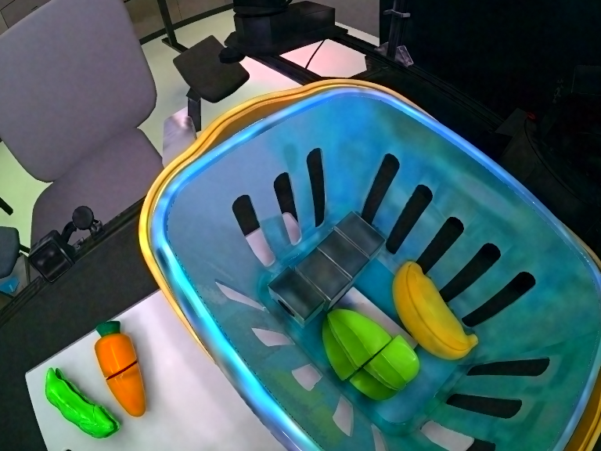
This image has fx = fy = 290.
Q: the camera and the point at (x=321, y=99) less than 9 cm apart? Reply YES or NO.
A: NO.
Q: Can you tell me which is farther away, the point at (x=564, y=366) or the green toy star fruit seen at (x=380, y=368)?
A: Looks like the green toy star fruit seen at (x=380, y=368).
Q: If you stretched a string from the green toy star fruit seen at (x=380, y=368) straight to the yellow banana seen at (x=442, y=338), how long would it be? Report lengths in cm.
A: Around 5.7 cm.
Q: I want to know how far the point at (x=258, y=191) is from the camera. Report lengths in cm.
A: 18.8 cm, roughly.
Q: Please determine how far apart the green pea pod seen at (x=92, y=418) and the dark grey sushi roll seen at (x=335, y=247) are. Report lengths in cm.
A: They're about 24.8 cm apart.
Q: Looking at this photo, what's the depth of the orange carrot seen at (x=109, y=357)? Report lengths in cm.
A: 17.8 cm.
